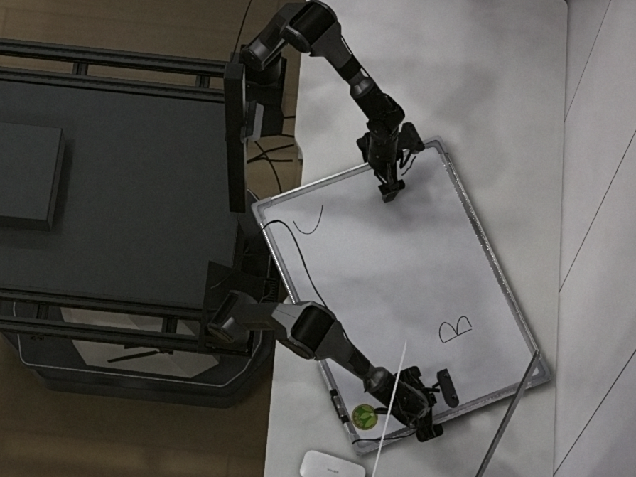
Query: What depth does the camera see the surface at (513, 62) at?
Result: 4.1m.
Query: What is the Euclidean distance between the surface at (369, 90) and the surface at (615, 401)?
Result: 0.9m.
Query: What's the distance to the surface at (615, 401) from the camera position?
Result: 3.1m.
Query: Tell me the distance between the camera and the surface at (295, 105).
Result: 4.9m.
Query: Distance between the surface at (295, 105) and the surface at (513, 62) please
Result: 0.9m.
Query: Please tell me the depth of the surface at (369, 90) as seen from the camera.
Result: 3.7m.
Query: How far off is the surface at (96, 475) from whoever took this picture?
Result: 4.5m.
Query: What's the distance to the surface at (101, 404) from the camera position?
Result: 4.5m.
